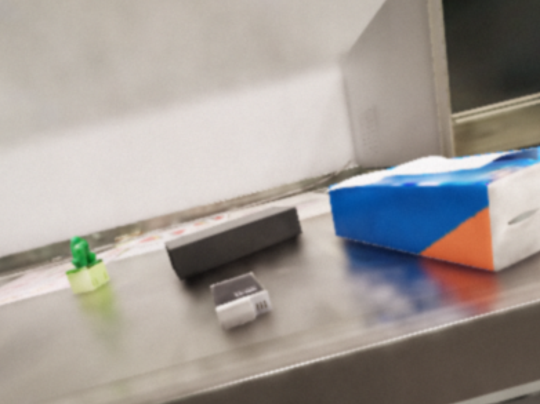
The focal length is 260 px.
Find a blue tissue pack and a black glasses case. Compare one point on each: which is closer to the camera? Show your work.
Blue tissue pack: at (398, 214), depth ≈ 18.7 cm
Black glasses case: at (282, 222), depth ≈ 30.4 cm
Comparison: 18.7 < 30.4
Closer: blue tissue pack
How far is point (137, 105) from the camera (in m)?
0.64
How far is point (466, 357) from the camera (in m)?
0.12
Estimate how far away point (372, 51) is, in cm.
48.8
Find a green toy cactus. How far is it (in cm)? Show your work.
Location: (95, 270)
Edge pixels: (71, 238), (93, 289)
Apparent size = √((93 − 71)² + (289 − 238)²) = 56 px
Real size ≈ 6.5 cm
Distance from the camera = focal length × real size / apparent size = 260 × 6.5 / 56 = 30.2 cm
